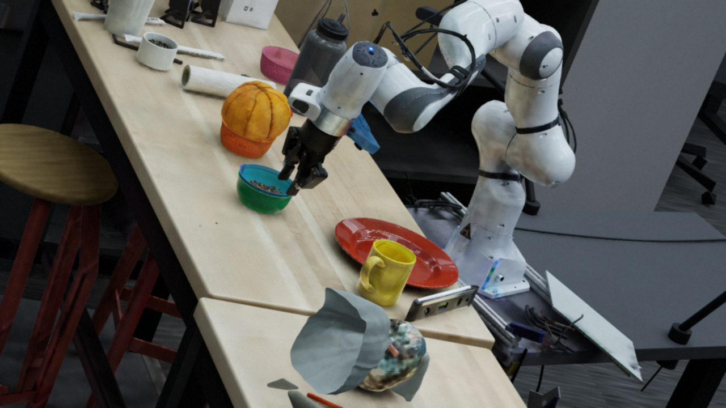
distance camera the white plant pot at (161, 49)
4.83 metres
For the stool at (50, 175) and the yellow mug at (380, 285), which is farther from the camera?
The stool
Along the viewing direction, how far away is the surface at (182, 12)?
5.13 metres
